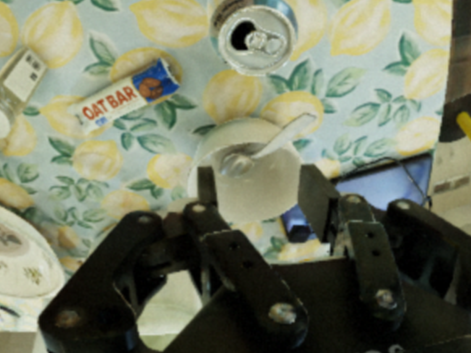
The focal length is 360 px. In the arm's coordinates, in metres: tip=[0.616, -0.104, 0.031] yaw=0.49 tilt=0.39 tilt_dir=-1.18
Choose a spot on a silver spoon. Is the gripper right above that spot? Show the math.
Silver spoon: pixel (230, 164)
Spot straight below the gripper: (235, 63)
Offset right in the image ≈ 0.016 m
Offset up in the image ≈ -0.210 m
Image right, in the arm's axes = (cos(yaw), sin(yaw)) = (cos(0.49), sin(0.49)) = (0.882, 0.471)
Image up, in the arm's axes = (-sin(yaw), cos(yaw)) = (-0.471, 0.882)
Move = offset right × image right + offset up × image up = 0.016 × (0.882, 0.471) + (-0.210) × (-0.471, 0.882) = (0.113, -0.178) m
Goal = tip + move = (0.616, -0.104) + (0.113, -0.178) = (0.729, -0.282) m
Distance to move = √(0.113² + (-0.178)²) = 0.211 m
Lined up (within 0.02 m)? 0.211 ≥ 0.02, so no
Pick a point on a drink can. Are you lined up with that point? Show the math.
Drink can: pixel (256, 18)
Spot straight below the gripper: (235, 63)
Offset right in the image ≈ 0.012 m
Offset up in the image ≈ 0.037 m
Image right, in the arm's axes = (cos(yaw), sin(yaw)) = (cos(0.49), sin(0.49)) = (0.882, 0.471)
Image up, in the arm's axes = (-sin(yaw), cos(yaw)) = (-0.471, 0.882)
Move = offset right × image right + offset up × image up = 0.012 × (0.882, 0.471) + 0.037 × (-0.471, 0.882) = (-0.007, 0.038) m
Goal = tip + move = (0.616, -0.104) + (-0.007, 0.038) = (0.609, -0.066) m
Distance to move = √((-0.007)² + 0.038²) = 0.039 m
Lined up (within 0.02 m)? 0.039 ≥ 0.02, so no
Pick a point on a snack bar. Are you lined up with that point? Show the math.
Snack bar: pixel (135, 89)
Spot straight below the gripper: (235, 63)
Offset right in the image ≈ -0.096 m
Offset up in the image ≈ -0.088 m
Image right, in the arm's axes = (cos(yaw), sin(yaw)) = (cos(0.49), sin(0.49)) = (0.882, 0.471)
Image up, in the arm's axes = (-sin(yaw), cos(yaw)) = (-0.471, 0.882)
Move = offset right × image right + offset up × image up = -0.096 × (0.882, 0.471) + (-0.088) × (-0.471, 0.882) = (-0.043, -0.123) m
Goal = tip + move = (0.616, -0.104) + (-0.043, -0.123) = (0.573, -0.227) m
Distance to move = √((-0.043)² + (-0.123)²) = 0.130 m
Lined up (within 0.02 m)? 0.130 ≥ 0.02, so no
